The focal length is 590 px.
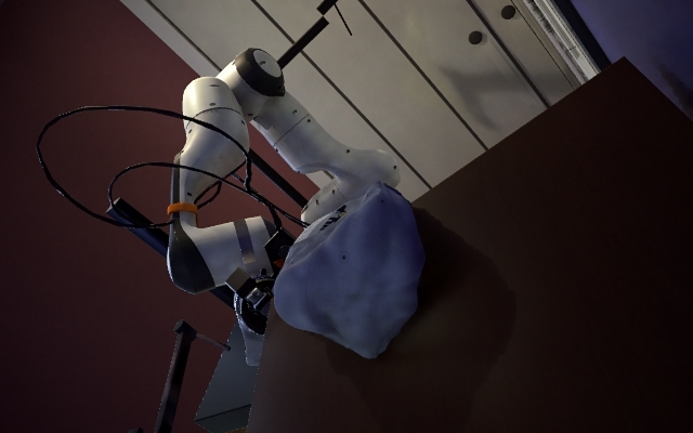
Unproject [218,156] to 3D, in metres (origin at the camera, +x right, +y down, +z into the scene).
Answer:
(-0.221, -0.104, 1.017)

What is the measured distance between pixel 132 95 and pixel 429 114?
119.5 cm

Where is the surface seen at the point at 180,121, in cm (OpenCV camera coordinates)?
(-68.5, -39.0, 243.2)

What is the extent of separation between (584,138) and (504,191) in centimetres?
7.1

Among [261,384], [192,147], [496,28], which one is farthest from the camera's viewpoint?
[496,28]

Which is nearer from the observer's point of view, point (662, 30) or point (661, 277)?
point (661, 277)

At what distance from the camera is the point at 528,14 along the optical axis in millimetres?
2135

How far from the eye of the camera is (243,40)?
222.9 cm

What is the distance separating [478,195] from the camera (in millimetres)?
493

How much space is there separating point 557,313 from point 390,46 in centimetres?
200.2

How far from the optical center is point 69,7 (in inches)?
85.71

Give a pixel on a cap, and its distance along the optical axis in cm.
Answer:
(351, 304), 43.0 cm

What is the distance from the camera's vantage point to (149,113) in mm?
2413

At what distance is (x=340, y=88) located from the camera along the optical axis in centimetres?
232.8

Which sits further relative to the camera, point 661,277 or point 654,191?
point 654,191

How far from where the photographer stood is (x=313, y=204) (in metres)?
1.295

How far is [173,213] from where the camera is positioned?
0.951 meters

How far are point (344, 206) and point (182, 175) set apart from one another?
50.4 centimetres
